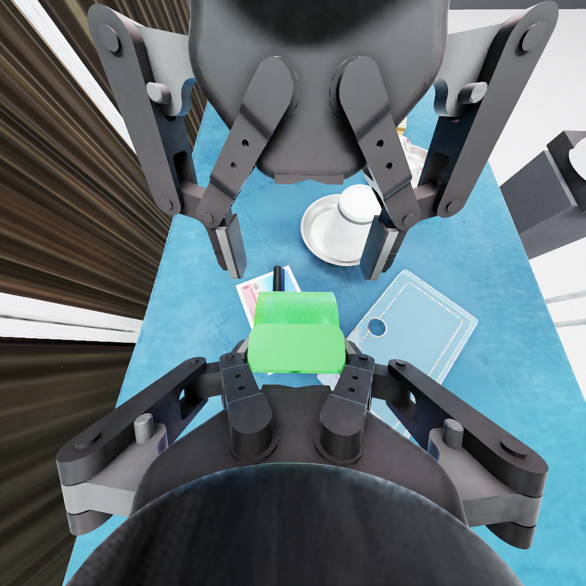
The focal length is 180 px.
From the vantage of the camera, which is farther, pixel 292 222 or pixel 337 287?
pixel 292 222

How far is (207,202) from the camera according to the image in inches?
3.50

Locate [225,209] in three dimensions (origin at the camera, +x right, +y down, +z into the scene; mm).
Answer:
(-33, -41, 91)

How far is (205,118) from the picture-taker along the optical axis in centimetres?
41.1

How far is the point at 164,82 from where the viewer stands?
0.219 ft

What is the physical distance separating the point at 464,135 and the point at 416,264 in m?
0.257

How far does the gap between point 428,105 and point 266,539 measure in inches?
26.73

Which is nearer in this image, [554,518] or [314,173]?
[314,173]

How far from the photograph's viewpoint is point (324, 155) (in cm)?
7.6

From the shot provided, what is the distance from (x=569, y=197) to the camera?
334mm

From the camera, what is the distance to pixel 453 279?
28.4cm

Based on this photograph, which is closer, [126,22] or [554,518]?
[126,22]

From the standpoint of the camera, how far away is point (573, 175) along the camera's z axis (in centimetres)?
33.6

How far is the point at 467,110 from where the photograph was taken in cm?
6.9

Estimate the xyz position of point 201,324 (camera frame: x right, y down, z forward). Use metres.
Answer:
(-0.132, 0.045, 0.266)

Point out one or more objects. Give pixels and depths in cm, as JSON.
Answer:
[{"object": "plate", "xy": [312, 233], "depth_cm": 31.0}, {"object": "green toy block", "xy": [310, 339], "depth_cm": 11.4}]

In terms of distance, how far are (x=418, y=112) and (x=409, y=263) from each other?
386 millimetres

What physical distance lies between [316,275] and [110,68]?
0.826 ft
